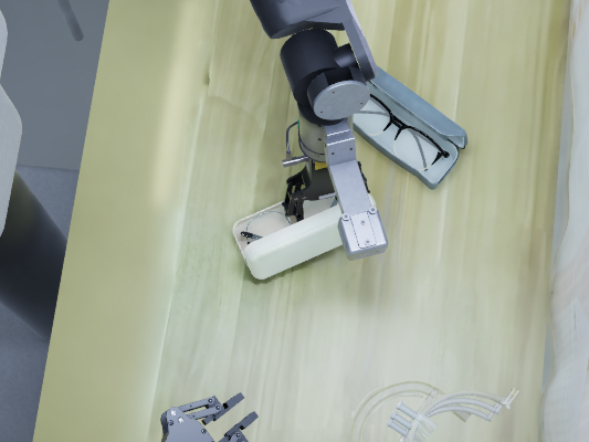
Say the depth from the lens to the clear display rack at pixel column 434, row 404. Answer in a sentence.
Measured from the camera, the clear display rack at pixel column 434, row 404 is 1.15 m away.
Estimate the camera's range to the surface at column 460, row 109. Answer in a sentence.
In camera coordinates, the surface at column 460, row 109 has a depth of 1.43 m.
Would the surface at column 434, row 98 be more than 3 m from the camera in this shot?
No
